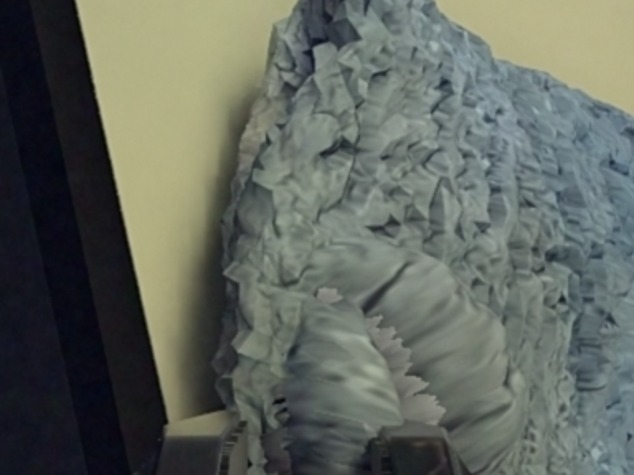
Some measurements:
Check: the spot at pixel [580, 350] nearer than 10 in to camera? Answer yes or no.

Yes

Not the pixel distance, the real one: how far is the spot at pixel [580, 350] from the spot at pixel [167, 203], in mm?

Somewhere around 64 mm.

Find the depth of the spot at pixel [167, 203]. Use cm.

About 15.1 cm.

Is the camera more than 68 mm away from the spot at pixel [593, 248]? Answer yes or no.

Yes

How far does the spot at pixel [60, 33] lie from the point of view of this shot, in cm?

I'd say 16.3 cm.

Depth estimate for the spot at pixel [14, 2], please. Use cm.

21.5 cm from the camera.

